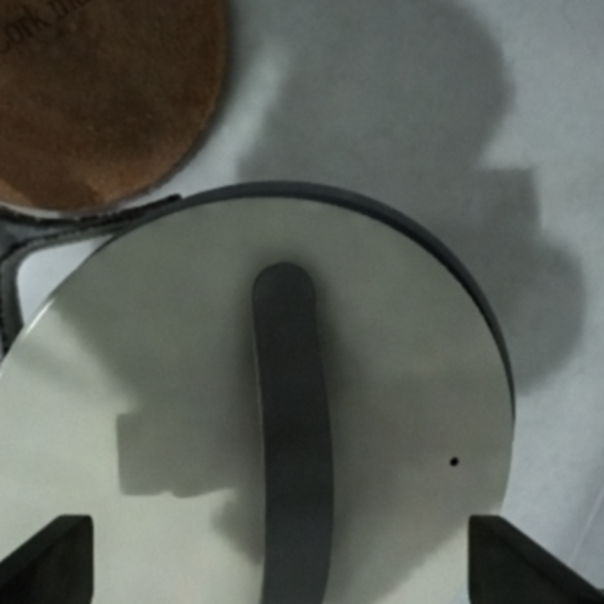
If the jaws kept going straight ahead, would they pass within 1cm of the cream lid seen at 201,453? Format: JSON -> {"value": false}
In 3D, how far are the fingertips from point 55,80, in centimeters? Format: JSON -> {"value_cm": 23.5}
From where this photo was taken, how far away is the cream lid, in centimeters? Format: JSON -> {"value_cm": 15.3}
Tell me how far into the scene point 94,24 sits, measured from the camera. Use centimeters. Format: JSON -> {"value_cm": 21.4}
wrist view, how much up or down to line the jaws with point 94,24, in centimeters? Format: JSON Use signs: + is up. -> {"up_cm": 20.7}
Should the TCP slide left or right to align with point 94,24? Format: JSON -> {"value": "left"}
